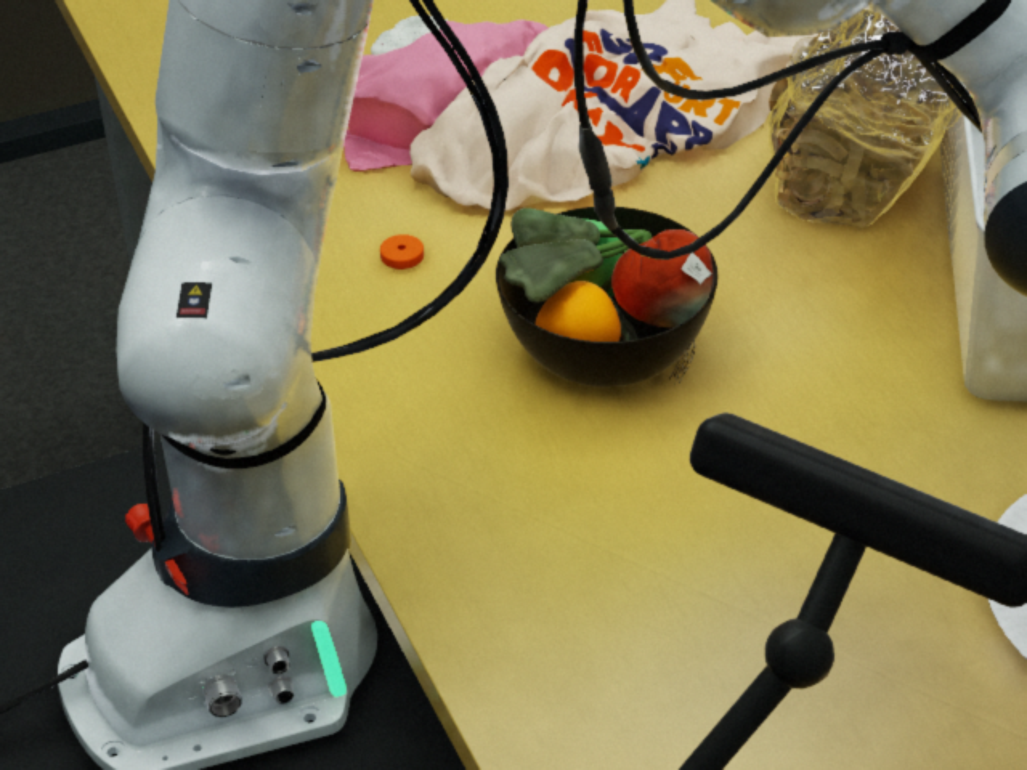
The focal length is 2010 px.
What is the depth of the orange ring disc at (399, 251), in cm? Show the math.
True size ≈ 3.5 cm
Edge pixels: (380, 251), (423, 251)
Size in pixels = 423 − 380 = 43 px
Depth = focal length × true size / size in pixels = 2010 × 3.5 / 43 = 163.6 cm
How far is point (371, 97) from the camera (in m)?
1.732
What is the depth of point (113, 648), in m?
1.341
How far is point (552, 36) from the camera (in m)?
1.745
